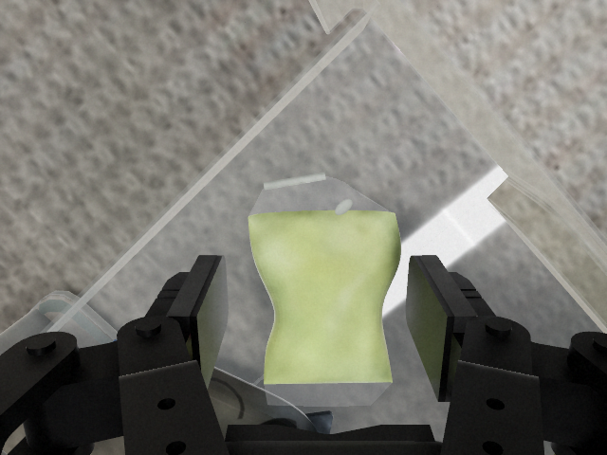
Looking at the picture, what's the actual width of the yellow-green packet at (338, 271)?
around 34 mm
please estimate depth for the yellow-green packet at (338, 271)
around 136 mm
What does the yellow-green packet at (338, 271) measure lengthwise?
around 68 mm
